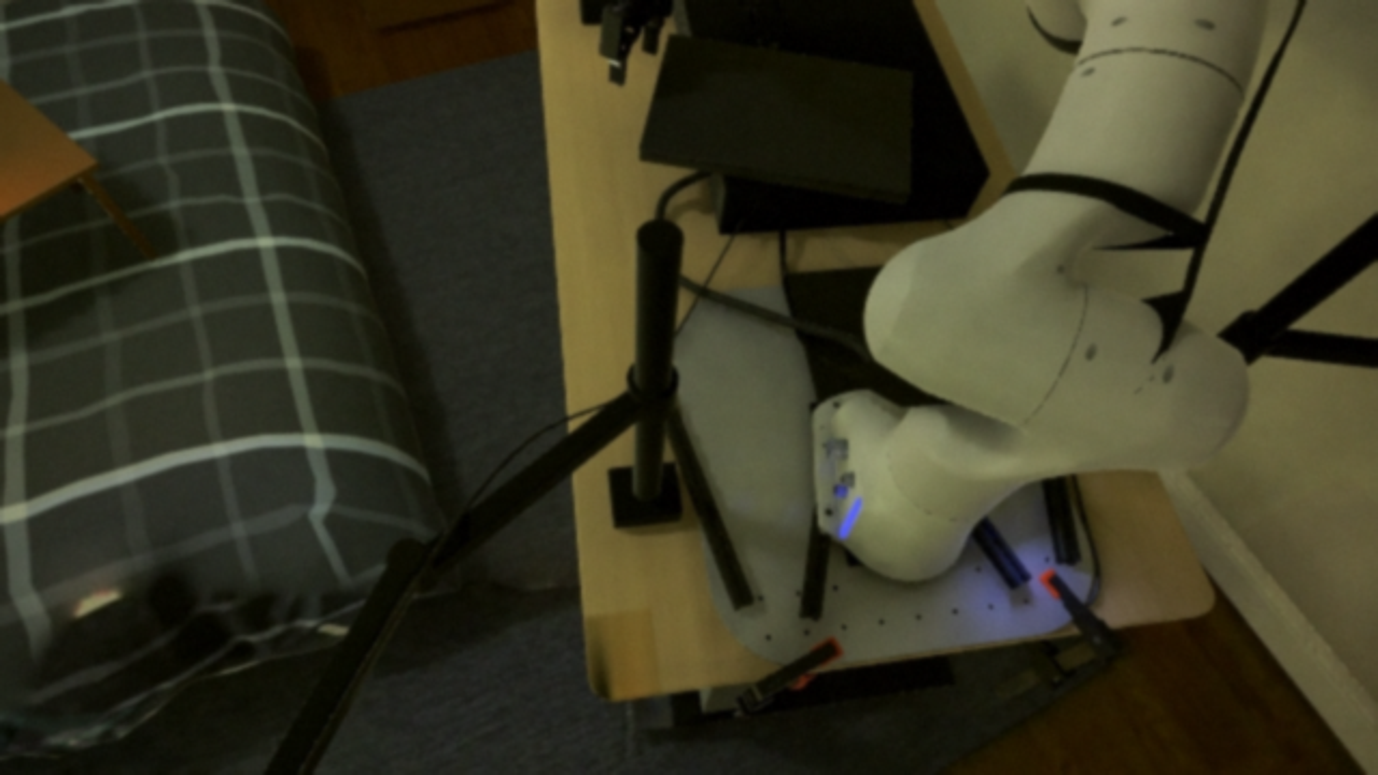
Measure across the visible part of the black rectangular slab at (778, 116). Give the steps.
True size ≈ 33.9 cm
Opposite edges: (652, 96), (910, 138)
Size in the image = √((910 - 652)² + (138 - 96)²) = 261 px
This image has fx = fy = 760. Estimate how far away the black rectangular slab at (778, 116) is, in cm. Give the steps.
Depth = focal length · true size / size in the image = 760 · 33.9 / 261 = 98.7 cm
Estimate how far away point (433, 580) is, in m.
0.536
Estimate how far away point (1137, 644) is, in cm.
168.5
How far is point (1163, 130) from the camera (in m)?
0.480
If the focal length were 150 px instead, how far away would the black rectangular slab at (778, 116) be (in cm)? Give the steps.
Depth = focal length · true size / size in the image = 150 · 33.9 / 261 = 19.5 cm
